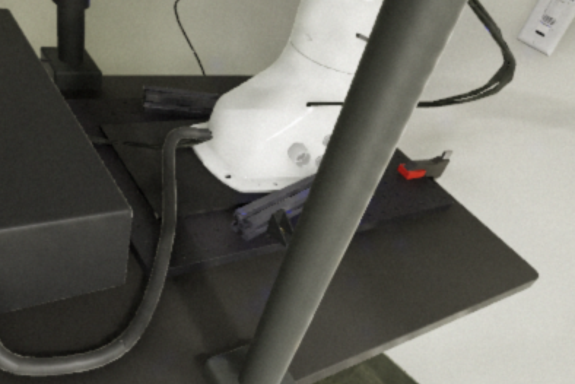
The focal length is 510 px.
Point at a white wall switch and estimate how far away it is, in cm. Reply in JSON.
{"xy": [556, 10], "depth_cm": 96.2}
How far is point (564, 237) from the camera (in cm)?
110.8
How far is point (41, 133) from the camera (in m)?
0.445
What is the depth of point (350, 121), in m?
0.244
